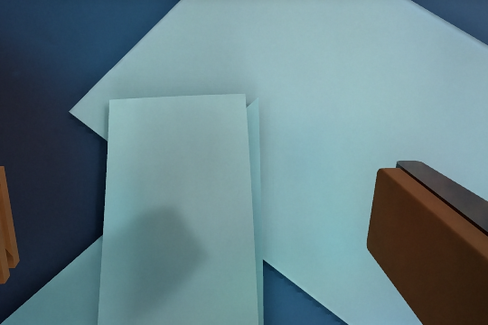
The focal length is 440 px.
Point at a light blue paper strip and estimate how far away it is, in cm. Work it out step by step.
Location: (194, 179)
Edges: (105, 209), (253, 209)
Apparent span = 253 − 105 = 148 px
True span ≈ 4.1 cm
Distance from the camera = focal length × true span ÷ apparent span = 440 × 4.1 ÷ 148 = 12.2 cm
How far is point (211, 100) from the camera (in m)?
0.13
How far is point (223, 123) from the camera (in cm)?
12.7
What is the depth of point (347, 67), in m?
0.14
